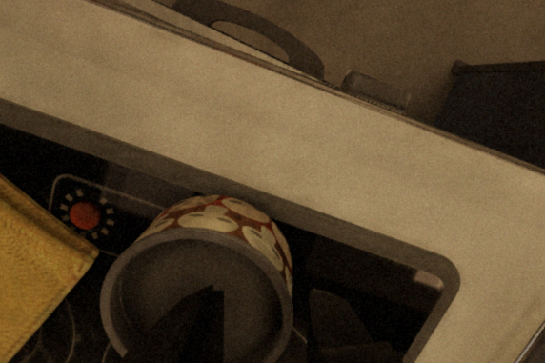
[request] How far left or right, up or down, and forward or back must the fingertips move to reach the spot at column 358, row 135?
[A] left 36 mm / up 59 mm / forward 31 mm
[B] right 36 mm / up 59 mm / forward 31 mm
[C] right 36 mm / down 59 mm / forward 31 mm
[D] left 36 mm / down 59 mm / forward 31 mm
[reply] [B]
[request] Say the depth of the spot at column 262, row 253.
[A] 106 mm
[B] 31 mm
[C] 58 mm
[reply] [A]
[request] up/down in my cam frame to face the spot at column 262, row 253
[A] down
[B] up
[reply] [B]
